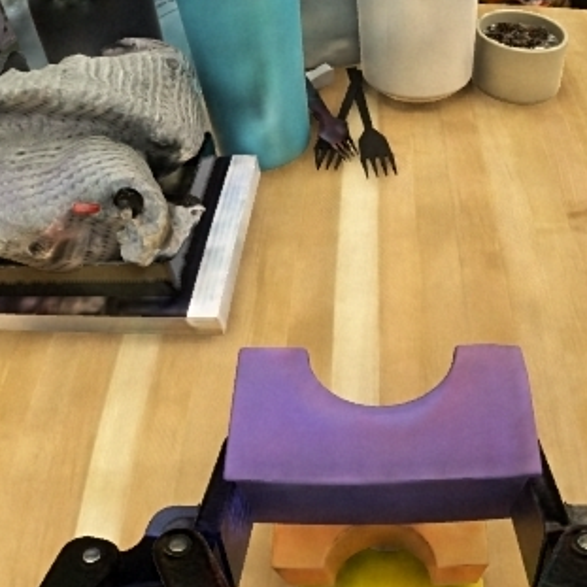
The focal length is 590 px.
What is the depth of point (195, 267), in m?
0.35
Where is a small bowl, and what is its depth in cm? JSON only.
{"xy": [501, 67], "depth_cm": 46.4}
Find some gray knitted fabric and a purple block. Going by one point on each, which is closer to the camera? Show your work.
Gray knitted fabric: at (95, 138), depth: about 30.3 cm
Purple block: at (291, 448), depth: about 13.7 cm
Comparison: 13.7 < 30.3
Answer: purple block
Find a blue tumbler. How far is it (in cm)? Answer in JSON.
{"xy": [236, 65], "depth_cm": 36.0}
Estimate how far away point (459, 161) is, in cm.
43.8
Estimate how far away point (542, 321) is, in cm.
34.1
